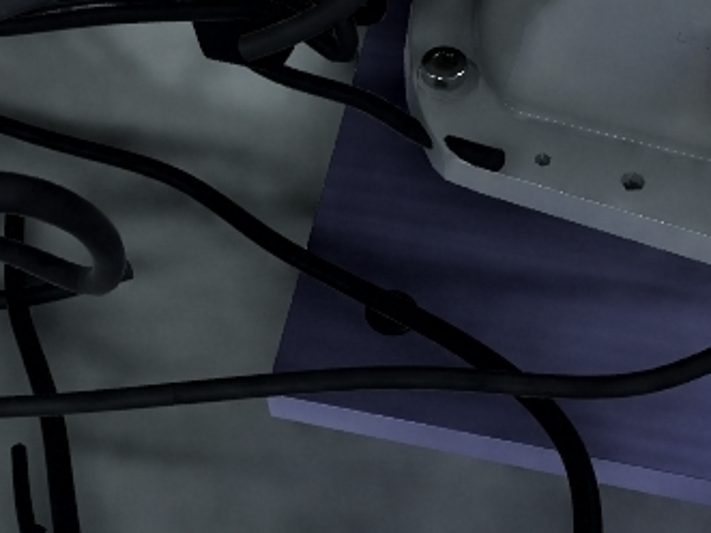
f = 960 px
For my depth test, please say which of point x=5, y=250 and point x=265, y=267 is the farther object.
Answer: point x=265, y=267
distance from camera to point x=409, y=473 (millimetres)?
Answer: 247
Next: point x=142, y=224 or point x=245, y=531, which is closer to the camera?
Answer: point x=245, y=531
